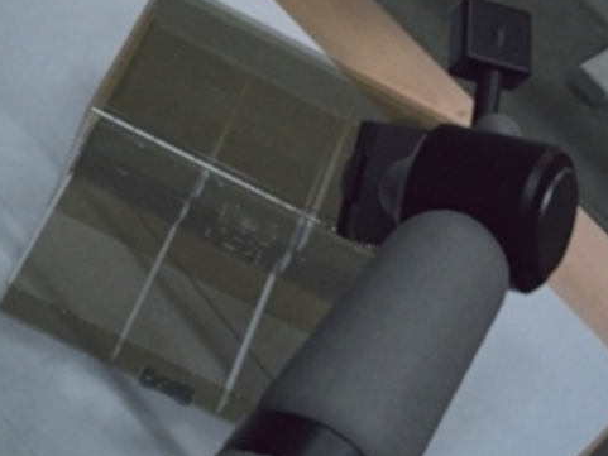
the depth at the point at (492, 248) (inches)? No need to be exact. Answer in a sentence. Measured from the camera, the point at (492, 248) is 21 inches away.
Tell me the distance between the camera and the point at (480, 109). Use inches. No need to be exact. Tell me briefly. The point at (480, 109) is at a depth of 29 inches.
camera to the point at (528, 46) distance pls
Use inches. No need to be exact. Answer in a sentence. The point at (528, 46) has a depth from the camera of 29 inches.
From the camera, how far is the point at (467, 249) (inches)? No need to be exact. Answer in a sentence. The point at (467, 249) lies at roughly 21 inches from the camera.
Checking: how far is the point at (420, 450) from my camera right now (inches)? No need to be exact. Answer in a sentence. From the viewpoint of this photo, the point at (420, 450) is 20 inches away.
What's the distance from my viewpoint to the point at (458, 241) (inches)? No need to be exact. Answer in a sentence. From the lens, the point at (458, 241) is about 21 inches away.
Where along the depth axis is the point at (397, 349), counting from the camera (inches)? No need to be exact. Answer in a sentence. The distance from the camera to the point at (397, 349) is 20 inches.
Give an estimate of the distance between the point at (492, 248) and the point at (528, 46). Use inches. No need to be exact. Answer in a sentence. The straight-line distance between the point at (492, 248) and the point at (528, 46) is 9 inches.
